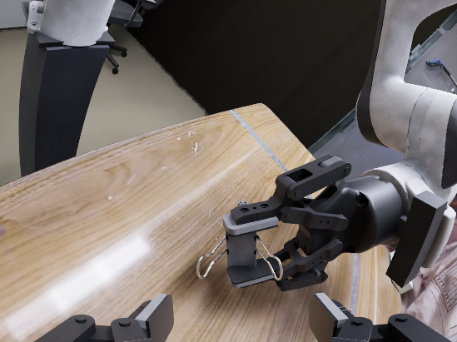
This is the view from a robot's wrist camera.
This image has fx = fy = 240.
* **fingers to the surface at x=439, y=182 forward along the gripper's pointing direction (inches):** 3.0
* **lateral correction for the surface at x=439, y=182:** right
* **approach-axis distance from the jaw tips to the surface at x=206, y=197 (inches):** 7.7
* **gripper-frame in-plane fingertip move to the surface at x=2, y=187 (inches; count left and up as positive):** 8.8, 2.5
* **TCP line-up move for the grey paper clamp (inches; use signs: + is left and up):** -0.1, 1.0
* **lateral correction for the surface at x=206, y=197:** left
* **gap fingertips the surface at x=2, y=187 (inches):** 9.2
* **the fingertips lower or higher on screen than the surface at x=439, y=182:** lower
